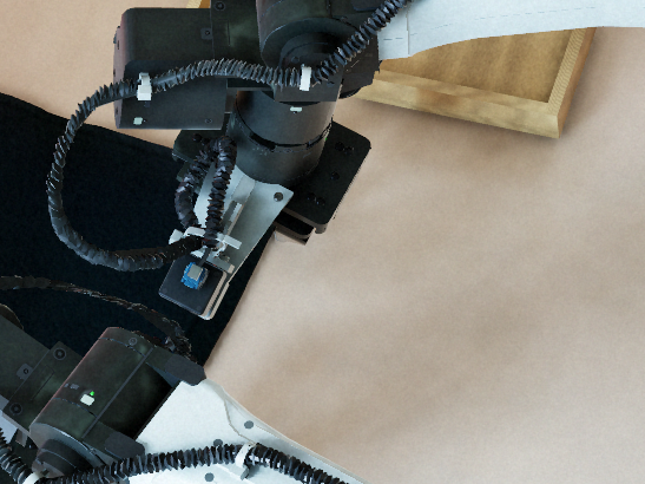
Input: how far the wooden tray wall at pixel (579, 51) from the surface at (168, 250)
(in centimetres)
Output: roughly 33 cm
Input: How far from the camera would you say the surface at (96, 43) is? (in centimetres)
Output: I'd say 221 cm.
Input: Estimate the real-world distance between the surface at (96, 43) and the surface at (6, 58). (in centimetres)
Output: approx 6 cm
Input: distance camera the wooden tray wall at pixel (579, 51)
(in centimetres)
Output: It's roughly 213 cm from the lens.
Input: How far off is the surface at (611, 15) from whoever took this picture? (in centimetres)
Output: The depth is 189 cm.
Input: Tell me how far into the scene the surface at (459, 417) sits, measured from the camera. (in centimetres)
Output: 203 cm.
